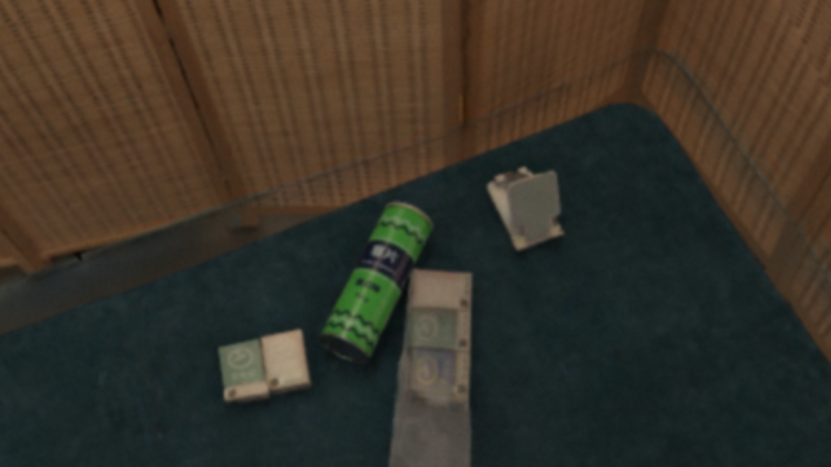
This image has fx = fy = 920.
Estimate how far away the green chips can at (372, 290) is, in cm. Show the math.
Real size ~ 20.2 cm
Edges: (340, 355), (411, 212)
Apparent size = sqrt((411 - 340)**2 + (355 - 212)**2) = 160 px
Distance = focal length * real size / apparent size = 920 * 20.2 / 160 = 116.2 cm
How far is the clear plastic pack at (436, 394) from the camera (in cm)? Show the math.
Real size ~ 8.7 cm
Edges: (394, 394), (468, 395)
Apparent size = sqrt((468 - 394)**2 + (395 - 394)**2) = 74 px
Distance = focal length * real size / apparent size = 920 * 8.7 / 74 = 108.2 cm
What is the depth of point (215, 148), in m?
1.875
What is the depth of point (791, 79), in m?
1.566
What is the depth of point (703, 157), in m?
1.961
